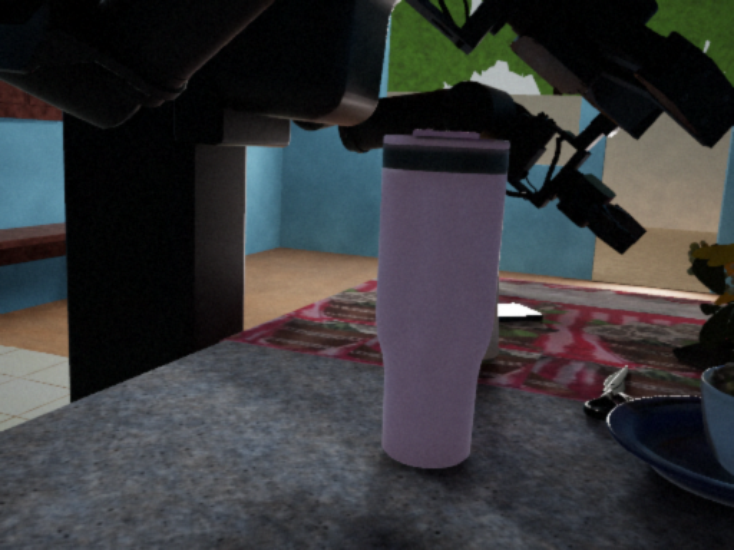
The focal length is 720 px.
Query: what is distance of the black handled scissors at pixel 615,381 to the camera
(in millimetres)
Result: approximately 739 millimeters
Query: what depth is the flower pot at pixel 717,257 at
(in millimetres)
Result: approximately 464 millimeters
Query: Is the spot at pixel 383,20 or the lilac lidded tumbler at pixel 433,410 the nearer one?
Result: the lilac lidded tumbler at pixel 433,410
